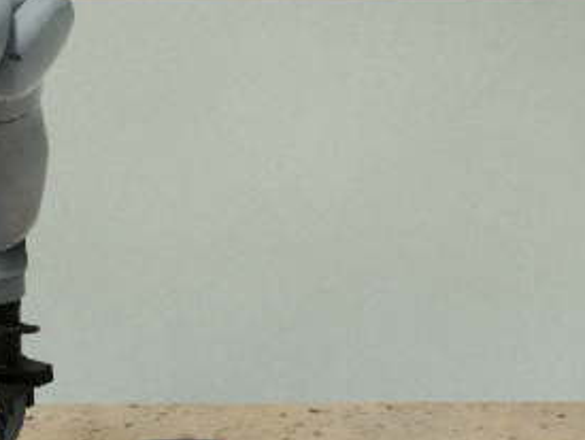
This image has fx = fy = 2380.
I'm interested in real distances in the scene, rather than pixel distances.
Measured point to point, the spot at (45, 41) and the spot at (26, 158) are 0.7 ft apart.
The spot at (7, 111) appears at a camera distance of 6.7 ft.
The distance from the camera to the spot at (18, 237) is 7.2 ft.
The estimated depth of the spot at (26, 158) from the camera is 6.9 ft.
